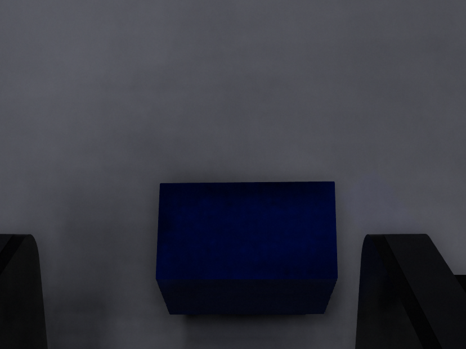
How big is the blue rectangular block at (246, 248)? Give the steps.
Real span ≈ 2.1 cm
Edges: (157, 248), (337, 248)
Span in pixels = 337 − 157 = 180 px
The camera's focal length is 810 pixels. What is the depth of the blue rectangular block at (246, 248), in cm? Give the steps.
Depth = focal length × real span / span in pixels = 810 × 2.1 / 180 = 9.4 cm
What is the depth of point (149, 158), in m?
0.126
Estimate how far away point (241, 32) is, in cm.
13.3
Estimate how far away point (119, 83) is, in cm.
13.0
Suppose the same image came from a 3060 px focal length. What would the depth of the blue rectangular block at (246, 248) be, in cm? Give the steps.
Depth = focal length × real span / span in pixels = 3060 × 2.1 / 180 = 35.7 cm
